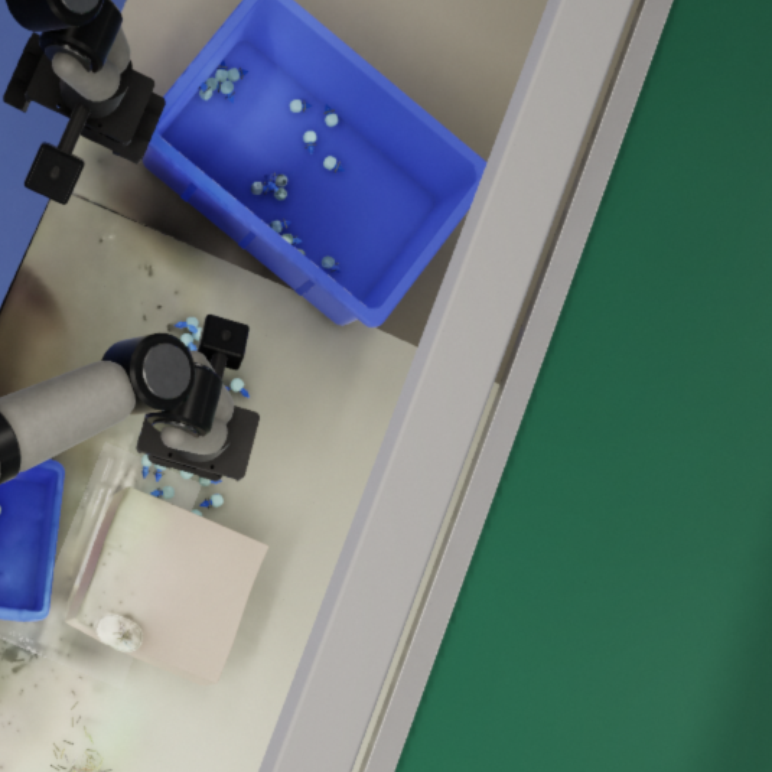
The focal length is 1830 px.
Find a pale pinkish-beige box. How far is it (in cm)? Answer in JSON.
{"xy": [185, 624], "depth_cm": 173.7}
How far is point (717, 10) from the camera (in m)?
1.996
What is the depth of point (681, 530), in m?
1.917
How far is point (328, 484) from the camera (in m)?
1.842
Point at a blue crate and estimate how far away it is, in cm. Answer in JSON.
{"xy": [237, 143], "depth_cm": 186.0}
